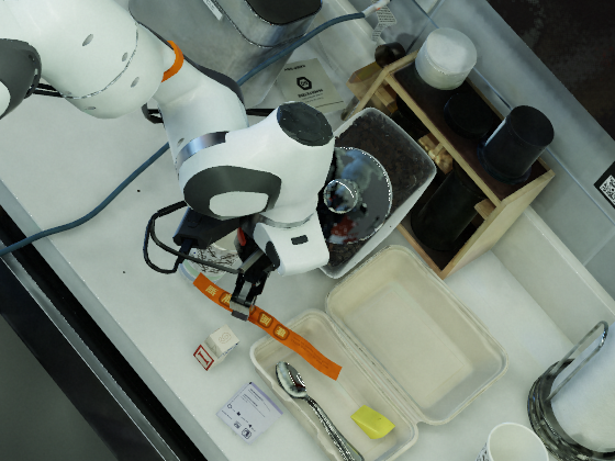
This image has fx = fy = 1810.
the pale purple packet at (250, 408) depth	2.35 metres
the dark cable at (38, 236) z-depth	2.37 metres
real distance the orange strip at (283, 337) to the dark cable at (38, 236)	0.35 metres
depth of the paper towel holder at (592, 457)	2.49 metres
distance between the spot at pixel (451, 24) and the pale purple packet at (250, 408)	0.64 metres
depth of the orange strip at (283, 337)	2.32 metres
the spot at pixel (604, 228) z-depth	2.53 metres
camera-to-spot at pixel (440, 213) distance	2.57 metres
